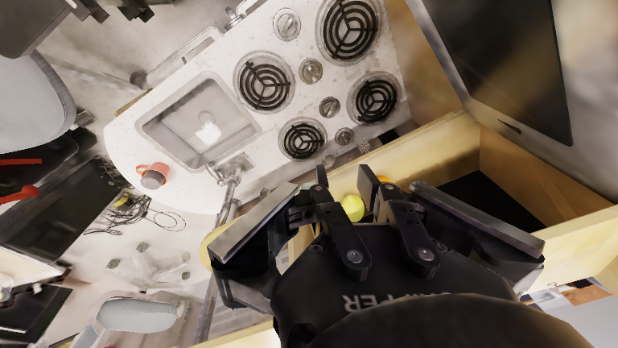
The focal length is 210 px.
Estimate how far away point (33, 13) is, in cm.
24.9
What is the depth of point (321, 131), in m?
0.542
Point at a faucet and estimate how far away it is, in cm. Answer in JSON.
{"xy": [219, 221], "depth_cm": 45.3}
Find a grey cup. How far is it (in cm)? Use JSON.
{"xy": [152, 184], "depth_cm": 52.1}
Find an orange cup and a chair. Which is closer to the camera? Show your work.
Orange cup: pixel (165, 170), depth ~ 54.5 cm
Chair: pixel (136, 312), depth ~ 138.1 cm
Comparison: 54.5 < 138.1
Closer: orange cup
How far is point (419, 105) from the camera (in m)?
0.464
